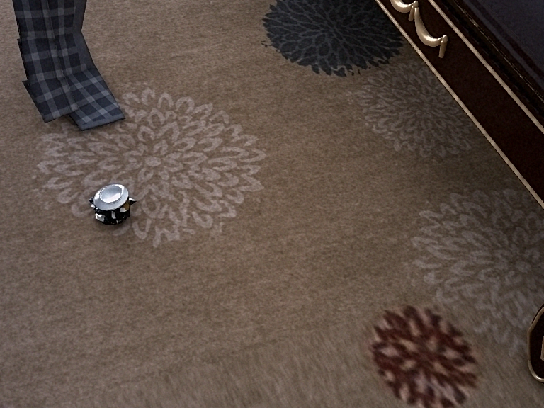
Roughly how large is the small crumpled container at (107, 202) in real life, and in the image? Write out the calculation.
Real span ≈ 7.8 cm
Opposite edges: (96, 218), (128, 191)
Span in pixels = √((128 - 96)² + (218 - 191)²) = 42 px
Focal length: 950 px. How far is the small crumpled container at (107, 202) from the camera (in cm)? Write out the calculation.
Depth = focal length · real span / span in pixels = 950 · 7.8 / 42 = 176.4 cm
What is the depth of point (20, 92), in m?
1.955
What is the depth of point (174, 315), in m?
1.620
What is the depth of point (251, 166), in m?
1.883
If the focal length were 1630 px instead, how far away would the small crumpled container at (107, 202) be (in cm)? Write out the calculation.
Depth = focal length · real span / span in pixels = 1630 · 7.8 / 42 = 302.7 cm
